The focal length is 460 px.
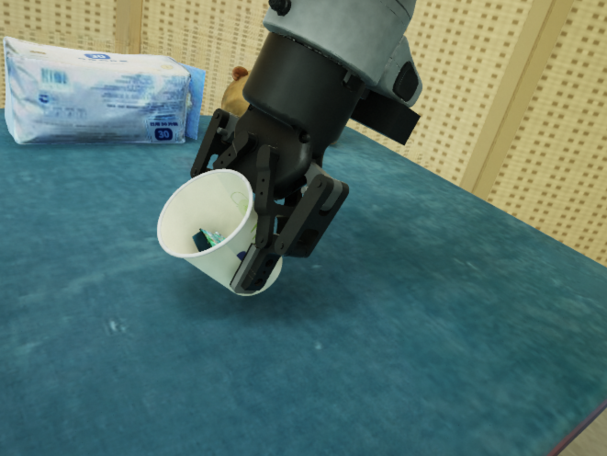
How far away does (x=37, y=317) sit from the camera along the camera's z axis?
0.32 meters

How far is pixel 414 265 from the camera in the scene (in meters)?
0.50

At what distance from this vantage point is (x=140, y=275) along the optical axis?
0.38 m

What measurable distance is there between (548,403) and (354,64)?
0.29 metres

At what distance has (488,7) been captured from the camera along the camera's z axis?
0.83 metres

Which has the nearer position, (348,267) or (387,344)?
(387,344)

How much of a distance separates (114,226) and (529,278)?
45.7 centimetres

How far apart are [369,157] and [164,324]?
1.822 feet

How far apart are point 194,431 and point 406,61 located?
0.28 meters

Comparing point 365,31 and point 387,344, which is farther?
point 387,344

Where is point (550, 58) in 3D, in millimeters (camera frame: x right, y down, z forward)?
(437, -300, 797)

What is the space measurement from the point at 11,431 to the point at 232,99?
1.803ft

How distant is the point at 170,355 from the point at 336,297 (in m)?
0.16

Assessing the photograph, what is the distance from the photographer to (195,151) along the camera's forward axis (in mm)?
650

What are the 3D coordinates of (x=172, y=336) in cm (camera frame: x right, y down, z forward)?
(-9.2, 7.7, 33.0)

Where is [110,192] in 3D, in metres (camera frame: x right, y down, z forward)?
(-0.203, -0.037, 0.492)

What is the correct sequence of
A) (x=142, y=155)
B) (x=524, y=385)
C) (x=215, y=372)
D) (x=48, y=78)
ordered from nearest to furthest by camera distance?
(x=215, y=372), (x=524, y=385), (x=48, y=78), (x=142, y=155)

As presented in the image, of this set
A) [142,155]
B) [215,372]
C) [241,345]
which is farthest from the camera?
[142,155]

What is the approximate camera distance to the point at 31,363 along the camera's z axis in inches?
11.24

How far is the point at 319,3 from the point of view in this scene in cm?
26.8

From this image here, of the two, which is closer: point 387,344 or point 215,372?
point 215,372

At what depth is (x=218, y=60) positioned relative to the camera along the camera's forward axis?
1180mm

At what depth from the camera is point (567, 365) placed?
15.81 inches
